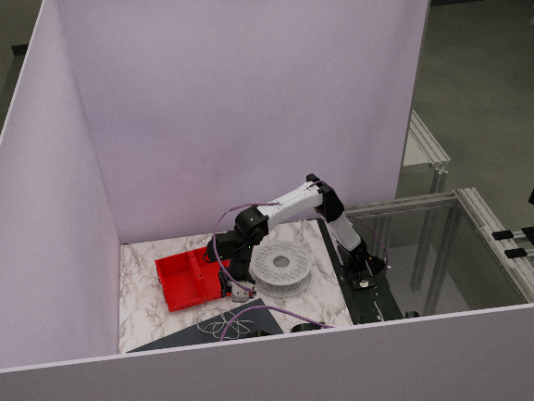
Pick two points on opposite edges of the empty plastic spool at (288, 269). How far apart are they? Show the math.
Actual size: about 19.0 cm
Edge pixels: (251, 269), (310, 269)
Size in pixels = 310 - 251 = 59 px
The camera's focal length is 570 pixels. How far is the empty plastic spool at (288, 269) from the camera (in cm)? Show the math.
Depth = focal length * actual size / size in pixels = 570 * 19.0 / 59 = 183.6 cm
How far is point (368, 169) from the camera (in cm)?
205.0
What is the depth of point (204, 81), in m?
1.705
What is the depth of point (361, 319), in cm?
174.2
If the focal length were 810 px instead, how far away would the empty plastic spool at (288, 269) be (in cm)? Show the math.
Depth = focal length * actual size / size in pixels = 810 * 19.0 / 59 = 260.8 cm
